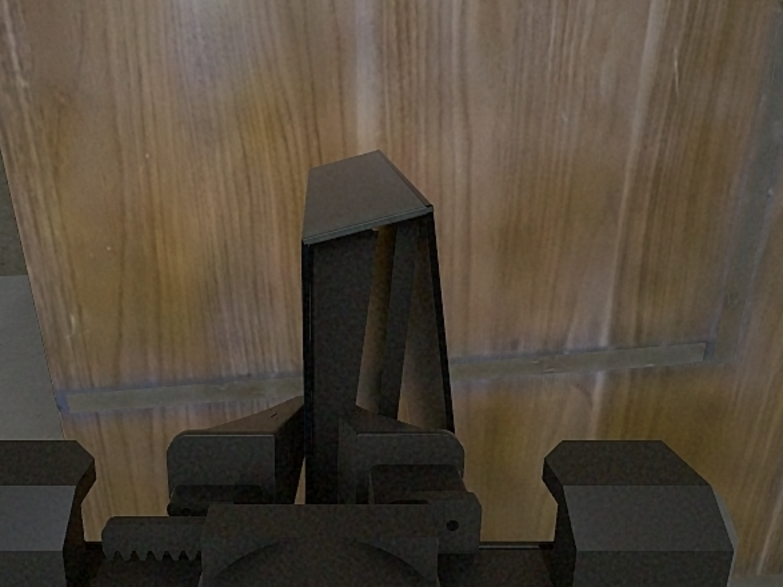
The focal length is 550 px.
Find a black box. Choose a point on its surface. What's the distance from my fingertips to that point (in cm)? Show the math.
Where the fingertips would meet: at (318, 404), depth ≈ 21.9 cm
Black box: at (348, 223), depth ≈ 14.9 cm
Ahead = object depth - fingertip depth = 14.9 - 21.9 = -7.0 cm
Right of the fingertips ≈ 0.8 cm
Down from the fingertips ≈ -6.8 cm
Distance = √(ahead² + right² + down²) = √((-7.0)² + 0.8² + (-6.8)²) = 9.8 cm
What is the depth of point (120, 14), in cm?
30.8
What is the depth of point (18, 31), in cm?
30.7
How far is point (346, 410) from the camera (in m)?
0.172
